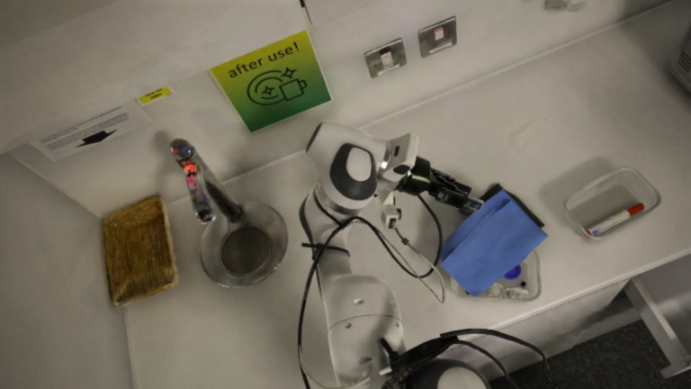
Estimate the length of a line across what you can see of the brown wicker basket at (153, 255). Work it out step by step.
Real span ≈ 17.0 cm
Opposite edges: (104, 258), (173, 244)
Span in the image = sqrt((173 - 104)^2 + (258 - 244)^2) = 70 px
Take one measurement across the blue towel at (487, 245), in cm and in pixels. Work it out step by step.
Real span ≈ 19.6 cm
Opposite edges: (453, 278), (524, 211)
Span in the image = sqrt((524 - 453)^2 + (278 - 211)^2) = 98 px
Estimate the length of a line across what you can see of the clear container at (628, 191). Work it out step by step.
Real span ≈ 17.5 cm
Opposite edges: (572, 224), (648, 181)
Span in the image = sqrt((648 - 572)^2 + (224 - 181)^2) = 87 px
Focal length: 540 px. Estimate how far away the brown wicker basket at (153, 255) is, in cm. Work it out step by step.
Distance = focal length * real span / span in the image = 540 * 17.0 / 70 = 131.1 cm
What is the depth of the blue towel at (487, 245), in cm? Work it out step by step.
Distance = focal length * real span / span in the image = 540 * 19.6 / 98 = 108.0 cm
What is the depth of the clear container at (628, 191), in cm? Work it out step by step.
Distance = focal length * real span / span in the image = 540 * 17.5 / 87 = 108.6 cm
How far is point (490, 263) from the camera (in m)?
1.088
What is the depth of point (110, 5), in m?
0.557
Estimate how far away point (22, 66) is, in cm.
58.1
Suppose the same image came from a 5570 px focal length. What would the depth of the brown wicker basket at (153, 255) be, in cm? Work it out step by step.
Distance = focal length * real span / span in the image = 5570 * 17.0 / 70 = 1352.7 cm
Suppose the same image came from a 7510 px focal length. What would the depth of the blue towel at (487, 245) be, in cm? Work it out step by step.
Distance = focal length * real span / span in the image = 7510 * 19.6 / 98 = 1502.0 cm
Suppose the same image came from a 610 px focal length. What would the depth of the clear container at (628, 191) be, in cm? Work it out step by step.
Distance = focal length * real span / span in the image = 610 * 17.5 / 87 = 122.7 cm
